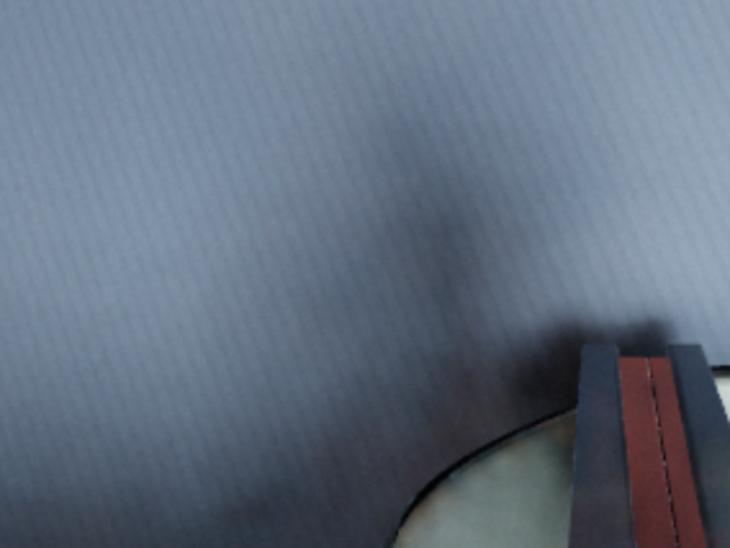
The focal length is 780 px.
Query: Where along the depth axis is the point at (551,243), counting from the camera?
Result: 0.088 metres
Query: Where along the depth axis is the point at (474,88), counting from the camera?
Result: 0.091 metres
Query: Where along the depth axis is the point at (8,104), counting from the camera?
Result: 0.112 metres
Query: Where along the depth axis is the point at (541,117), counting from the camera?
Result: 0.088 metres
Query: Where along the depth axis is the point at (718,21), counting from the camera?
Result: 0.082 metres
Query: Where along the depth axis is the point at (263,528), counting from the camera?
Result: 0.099 metres
